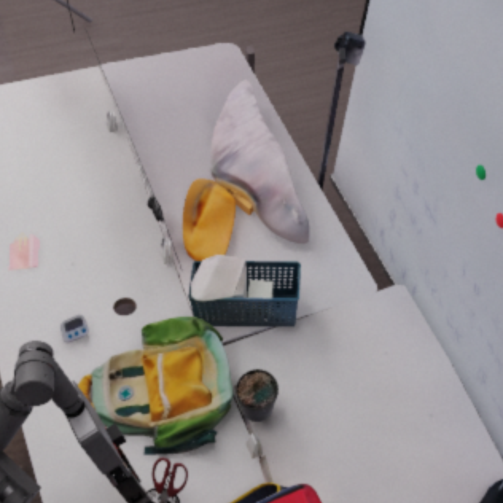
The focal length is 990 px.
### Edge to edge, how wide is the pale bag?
~0.7 ft.

